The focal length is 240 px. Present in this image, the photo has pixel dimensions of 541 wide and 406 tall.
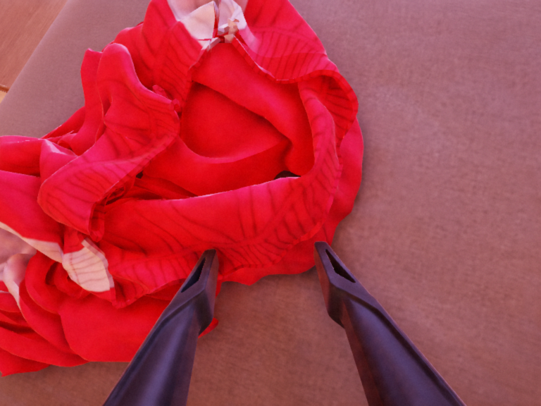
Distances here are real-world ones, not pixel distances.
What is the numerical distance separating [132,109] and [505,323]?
0.186m

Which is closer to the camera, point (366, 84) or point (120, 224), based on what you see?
point (120, 224)

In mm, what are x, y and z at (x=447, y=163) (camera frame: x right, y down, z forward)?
(88, -20, 127)

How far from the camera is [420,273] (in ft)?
0.387

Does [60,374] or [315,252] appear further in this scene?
[60,374]

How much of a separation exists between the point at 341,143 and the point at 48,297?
14.8cm

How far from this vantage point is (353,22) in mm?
150

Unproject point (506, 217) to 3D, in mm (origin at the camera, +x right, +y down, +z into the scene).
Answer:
(110, 7, 121)

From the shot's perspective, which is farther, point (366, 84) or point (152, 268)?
point (366, 84)

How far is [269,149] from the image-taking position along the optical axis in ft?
0.357

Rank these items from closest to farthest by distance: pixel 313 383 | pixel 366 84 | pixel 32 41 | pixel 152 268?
pixel 152 268, pixel 313 383, pixel 366 84, pixel 32 41

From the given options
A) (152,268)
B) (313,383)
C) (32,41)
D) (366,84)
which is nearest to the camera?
(152,268)

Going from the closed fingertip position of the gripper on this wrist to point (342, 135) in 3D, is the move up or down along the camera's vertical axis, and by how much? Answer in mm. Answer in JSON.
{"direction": "up", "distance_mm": 46}

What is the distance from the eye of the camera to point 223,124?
0.106 metres

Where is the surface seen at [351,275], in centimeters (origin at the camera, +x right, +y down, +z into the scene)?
(2.5, 2.3, 7.8)

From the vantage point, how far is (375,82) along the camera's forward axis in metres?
0.139

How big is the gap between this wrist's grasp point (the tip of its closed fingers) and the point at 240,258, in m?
0.015

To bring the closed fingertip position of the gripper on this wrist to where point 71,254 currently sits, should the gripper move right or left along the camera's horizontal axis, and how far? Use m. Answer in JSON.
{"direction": "left", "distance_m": 0.082}

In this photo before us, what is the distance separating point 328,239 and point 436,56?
0.120 meters

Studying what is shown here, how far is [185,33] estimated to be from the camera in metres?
0.095

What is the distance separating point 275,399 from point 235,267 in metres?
0.066

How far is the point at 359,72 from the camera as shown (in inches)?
5.54

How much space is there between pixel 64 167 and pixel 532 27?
0.244 metres

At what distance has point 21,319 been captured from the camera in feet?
0.323

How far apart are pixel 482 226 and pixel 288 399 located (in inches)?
4.80

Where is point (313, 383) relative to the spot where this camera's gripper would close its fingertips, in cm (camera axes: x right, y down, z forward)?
(2.1, 6.5, 1.6)

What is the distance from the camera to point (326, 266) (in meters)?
0.083
